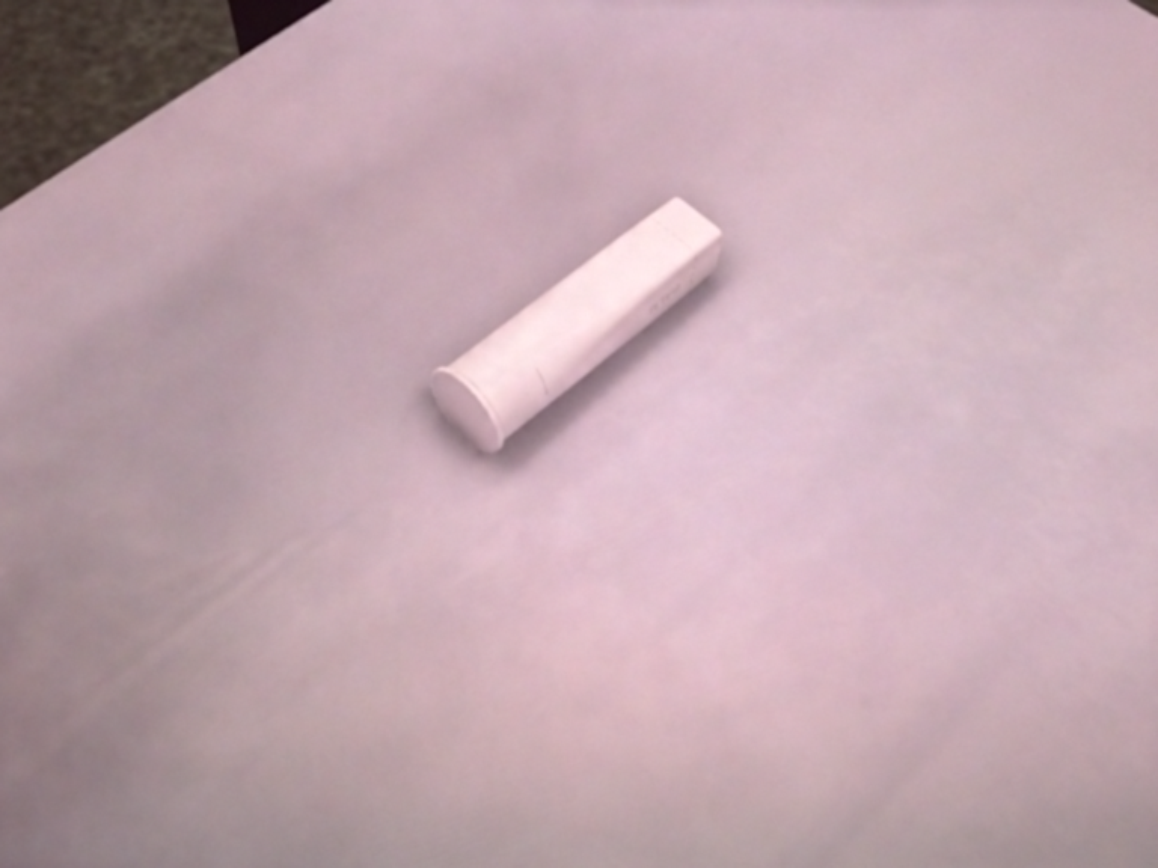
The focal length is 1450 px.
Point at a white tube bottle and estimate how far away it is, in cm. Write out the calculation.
Location: (646, 279)
Edge pixels: (450, 423), (701, 215)
Span in pixels = √((701 − 450)² + (423 − 215)²) = 326 px
Actual span ≈ 9.0 cm
Distance = focal length × actual span / span in pixels = 1450 × 9.0 / 326 = 40.0 cm
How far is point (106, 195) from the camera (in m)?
0.41
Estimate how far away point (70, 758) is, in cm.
32.9
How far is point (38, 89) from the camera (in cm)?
125.2
